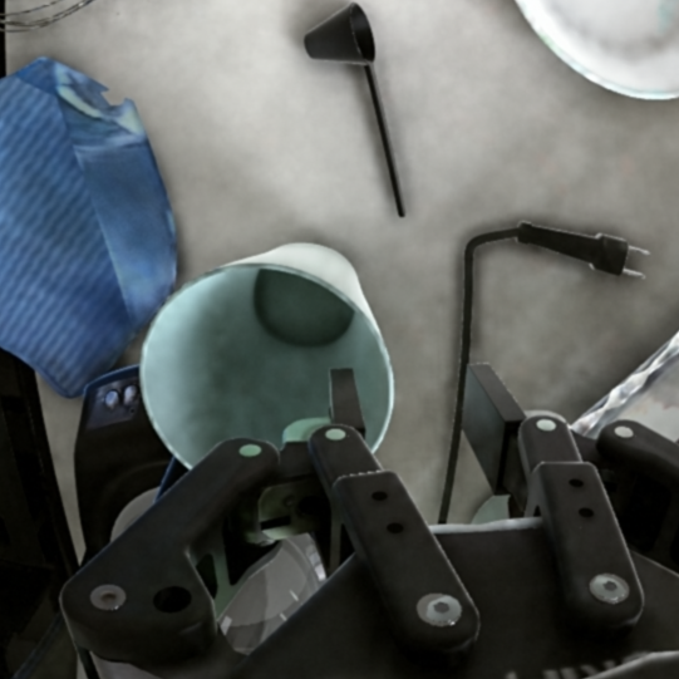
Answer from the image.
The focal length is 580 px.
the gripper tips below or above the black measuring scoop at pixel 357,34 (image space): below
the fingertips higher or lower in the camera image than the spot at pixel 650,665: higher
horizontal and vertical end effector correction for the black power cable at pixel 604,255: right: 12.4 cm / up: 2.3 cm
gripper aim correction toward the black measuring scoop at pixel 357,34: left: 0.5 cm / up: 12.7 cm
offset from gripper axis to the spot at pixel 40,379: left: 20.2 cm / down: 7.5 cm
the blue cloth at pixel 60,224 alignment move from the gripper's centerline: left: 16.5 cm / up: 3.0 cm
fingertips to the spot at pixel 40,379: 27.4 cm
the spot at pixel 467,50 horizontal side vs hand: right
